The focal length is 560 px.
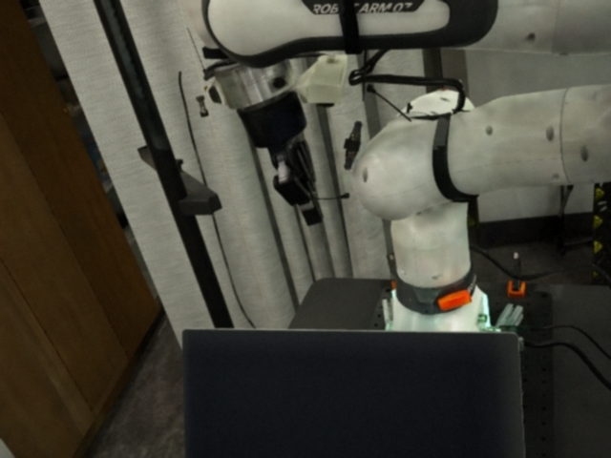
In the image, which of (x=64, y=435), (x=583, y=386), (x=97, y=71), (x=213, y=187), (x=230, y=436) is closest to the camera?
(x=230, y=436)

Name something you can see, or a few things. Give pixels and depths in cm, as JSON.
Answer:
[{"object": "brown cabinet door", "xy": [47, 129], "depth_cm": 208.6}]

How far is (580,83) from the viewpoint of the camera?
2261mm

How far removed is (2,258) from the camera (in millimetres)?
1826

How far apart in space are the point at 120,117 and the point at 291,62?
1.490 feet

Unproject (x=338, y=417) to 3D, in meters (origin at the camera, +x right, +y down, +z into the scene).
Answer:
(0.032, 0.182, 0.541)

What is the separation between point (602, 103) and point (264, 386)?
452 mm

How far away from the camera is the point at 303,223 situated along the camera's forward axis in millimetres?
1388

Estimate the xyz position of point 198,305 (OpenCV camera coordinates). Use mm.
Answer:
(-307, 220, 1602)

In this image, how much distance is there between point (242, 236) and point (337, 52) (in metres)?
0.562

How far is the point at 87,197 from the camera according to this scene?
89.57 inches

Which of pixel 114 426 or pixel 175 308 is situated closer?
pixel 175 308

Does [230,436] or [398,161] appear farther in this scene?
[398,161]

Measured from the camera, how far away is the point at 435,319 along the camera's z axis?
813mm

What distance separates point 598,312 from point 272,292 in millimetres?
747

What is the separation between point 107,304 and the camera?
2.335m

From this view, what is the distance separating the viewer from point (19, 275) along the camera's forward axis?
6.200 ft

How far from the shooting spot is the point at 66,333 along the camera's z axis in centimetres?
208.2
